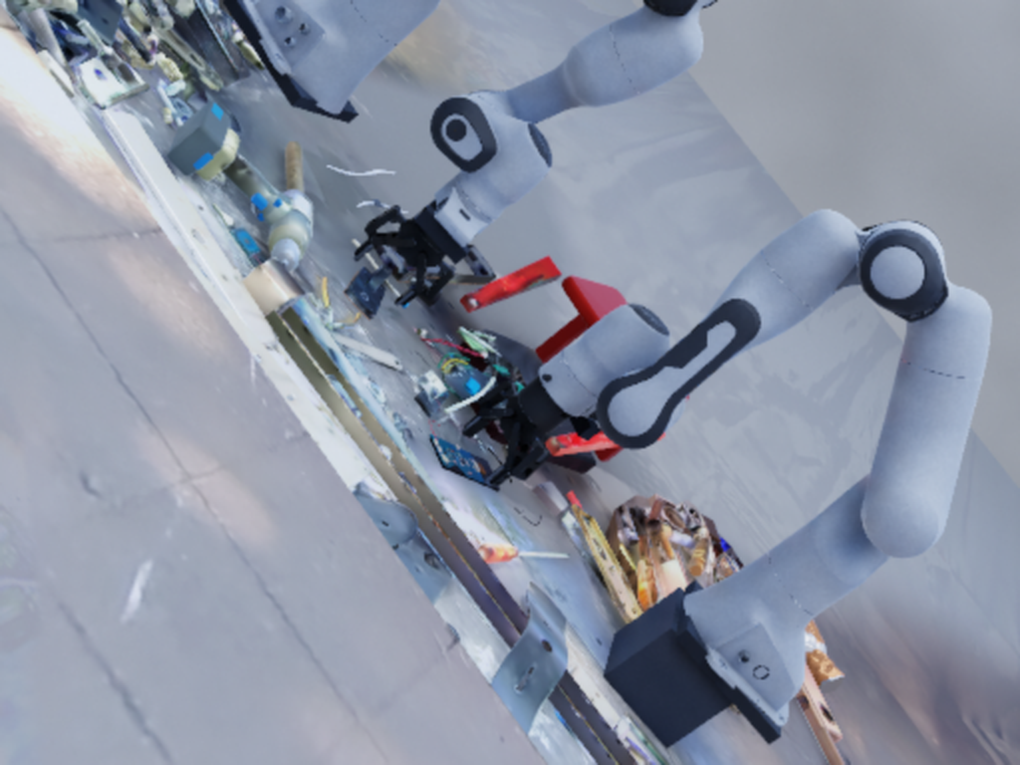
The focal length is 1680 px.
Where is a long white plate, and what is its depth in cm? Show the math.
Position in the image: (140, 142)
Opposite edges: (112, 107), (265, 342)
Span in the image = sqrt((265 - 112)**2 + (342 - 107)**2) = 280 px
True span ~ 39.0 cm
Depth = focal length * true span / span in the image = 1680 * 39.0 / 280 = 234.0 cm
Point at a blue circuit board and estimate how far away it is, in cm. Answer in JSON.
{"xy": [477, 467], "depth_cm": 246.4}
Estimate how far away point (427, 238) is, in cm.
248.2
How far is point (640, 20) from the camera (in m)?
2.336
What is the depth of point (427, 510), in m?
2.247
